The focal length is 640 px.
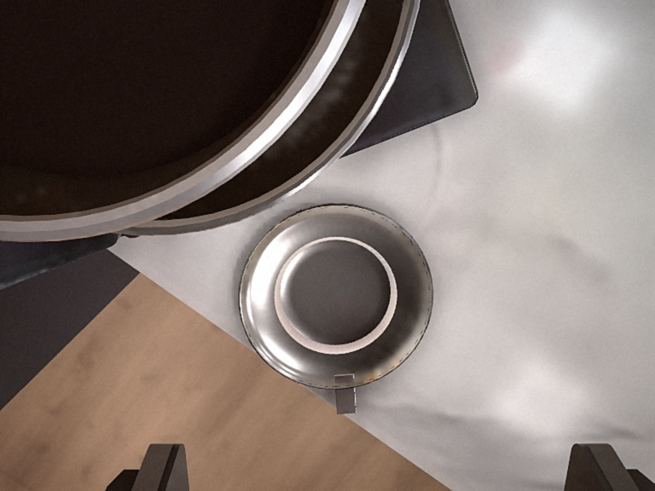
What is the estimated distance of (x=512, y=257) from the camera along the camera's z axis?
243 millimetres

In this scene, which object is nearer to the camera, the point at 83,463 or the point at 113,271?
the point at 113,271

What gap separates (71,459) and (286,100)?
4.236ft

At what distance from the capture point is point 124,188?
0.236 feet

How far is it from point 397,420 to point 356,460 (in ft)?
3.255

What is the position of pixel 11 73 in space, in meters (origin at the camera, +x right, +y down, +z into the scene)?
(-0.040, -0.022, 0.082)

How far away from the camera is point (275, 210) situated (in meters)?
0.238

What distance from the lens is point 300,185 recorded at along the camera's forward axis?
11.2 centimetres

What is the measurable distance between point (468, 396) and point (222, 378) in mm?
947

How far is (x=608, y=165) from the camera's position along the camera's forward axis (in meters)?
0.235

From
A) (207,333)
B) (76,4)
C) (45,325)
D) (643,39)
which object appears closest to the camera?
(76,4)

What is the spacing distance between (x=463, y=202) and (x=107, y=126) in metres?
0.174

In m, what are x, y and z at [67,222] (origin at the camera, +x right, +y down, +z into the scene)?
(-0.027, -0.002, 0.065)

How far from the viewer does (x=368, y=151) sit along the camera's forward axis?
0.233 meters

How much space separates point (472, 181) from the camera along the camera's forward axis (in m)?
0.236

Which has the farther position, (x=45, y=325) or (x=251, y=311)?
(x=45, y=325)

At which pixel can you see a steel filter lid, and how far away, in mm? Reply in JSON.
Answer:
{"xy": [363, 286], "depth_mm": 244}

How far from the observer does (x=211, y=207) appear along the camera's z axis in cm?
11.5
